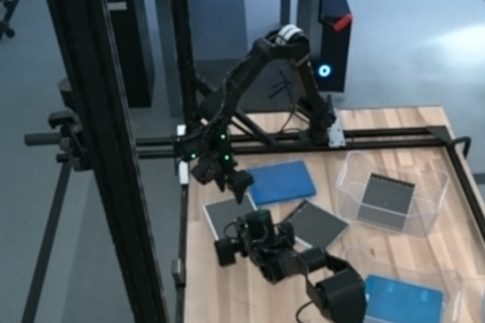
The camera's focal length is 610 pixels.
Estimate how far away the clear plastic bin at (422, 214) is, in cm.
148.6
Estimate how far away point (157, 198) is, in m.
2.658
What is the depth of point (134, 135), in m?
2.959
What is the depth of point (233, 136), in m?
1.763
